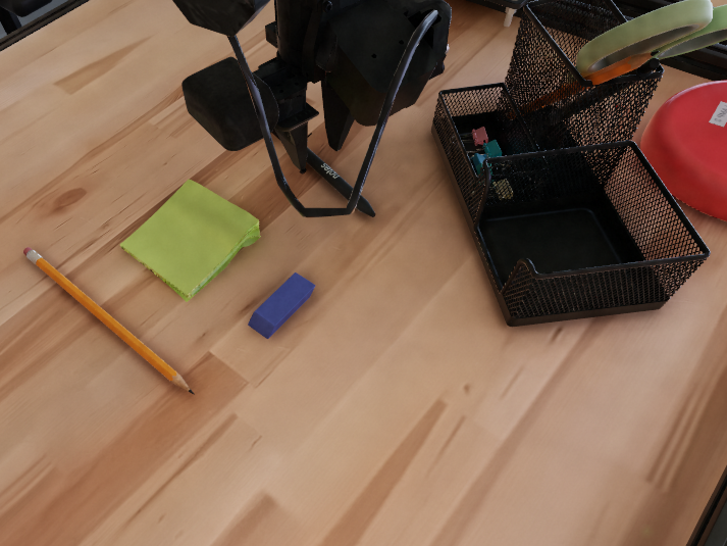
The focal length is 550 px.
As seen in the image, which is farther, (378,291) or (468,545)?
(378,291)

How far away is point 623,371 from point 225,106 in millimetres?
291

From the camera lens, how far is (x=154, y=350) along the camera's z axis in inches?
13.78

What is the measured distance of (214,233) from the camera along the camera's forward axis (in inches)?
15.81

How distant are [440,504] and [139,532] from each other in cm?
17.0

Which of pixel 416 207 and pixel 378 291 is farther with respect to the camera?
pixel 416 207

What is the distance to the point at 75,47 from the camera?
0.567 m

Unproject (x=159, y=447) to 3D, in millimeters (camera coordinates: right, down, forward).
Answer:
(-125, 107, 309)

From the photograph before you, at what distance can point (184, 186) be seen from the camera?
428 millimetres

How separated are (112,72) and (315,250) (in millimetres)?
313

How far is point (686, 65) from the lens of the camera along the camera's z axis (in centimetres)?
55.8

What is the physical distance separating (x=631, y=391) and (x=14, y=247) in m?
0.445

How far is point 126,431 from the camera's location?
1.028 ft

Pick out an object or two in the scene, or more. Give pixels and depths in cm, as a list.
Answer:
- orange pencil [152, 359]: 33.7 cm
- black mesh organizer [564, 237]: 43.0 cm

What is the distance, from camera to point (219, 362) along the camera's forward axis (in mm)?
348

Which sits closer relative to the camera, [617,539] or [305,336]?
[617,539]

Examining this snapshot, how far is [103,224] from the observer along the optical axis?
417 millimetres

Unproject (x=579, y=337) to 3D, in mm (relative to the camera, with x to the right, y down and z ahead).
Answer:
(133, 44, 381)
